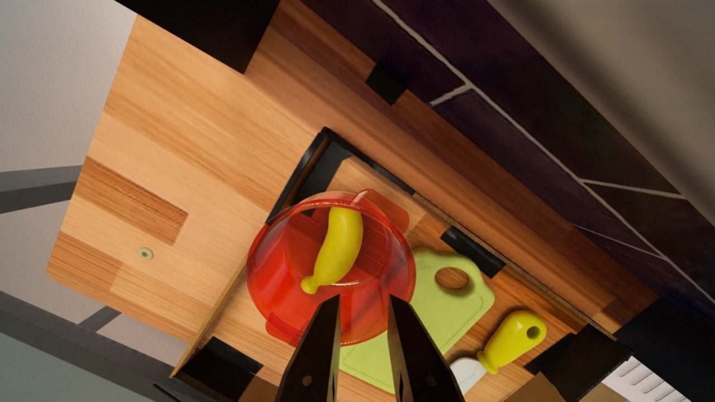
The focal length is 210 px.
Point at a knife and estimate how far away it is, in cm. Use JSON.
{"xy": [511, 334], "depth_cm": 16.3}
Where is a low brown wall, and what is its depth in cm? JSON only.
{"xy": [528, 276], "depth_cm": 14.0}
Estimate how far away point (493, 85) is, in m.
0.07
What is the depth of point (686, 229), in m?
0.07
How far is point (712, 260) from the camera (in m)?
0.08
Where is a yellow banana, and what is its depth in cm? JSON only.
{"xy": [347, 224], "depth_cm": 12.4}
